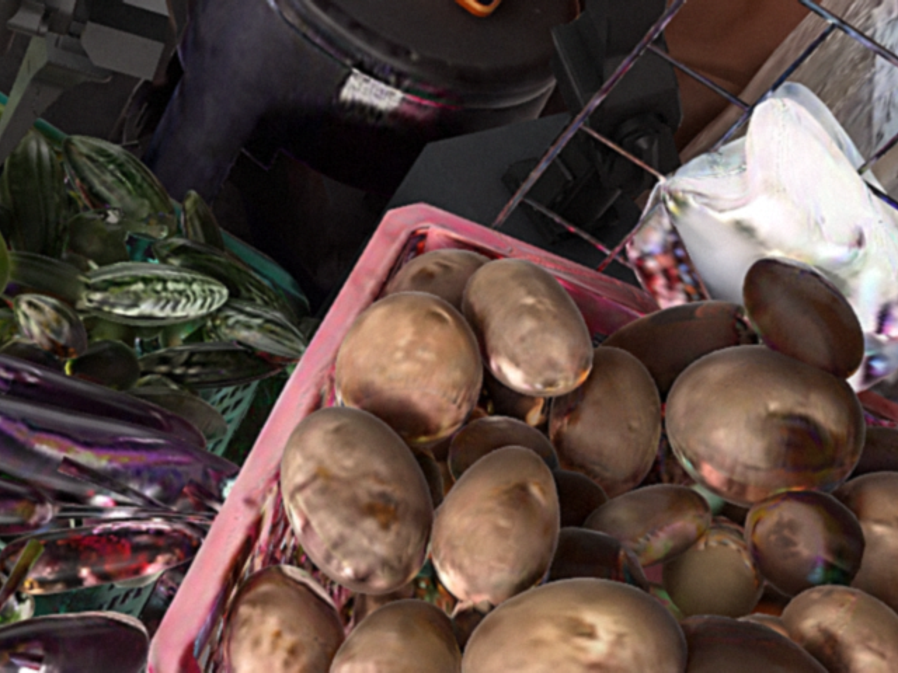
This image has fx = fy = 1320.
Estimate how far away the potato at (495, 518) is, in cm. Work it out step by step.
Real size ≈ 6.2 cm
Opposite edges: (495, 450), (495, 604)
Size in the image = 604 − 450 = 154 px
Depth = focal length × real size ÷ size in the image = 1320 × 6.2 ÷ 154 = 53.1 cm
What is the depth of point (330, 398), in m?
0.589
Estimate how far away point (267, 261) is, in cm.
77.2
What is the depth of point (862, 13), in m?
1.013
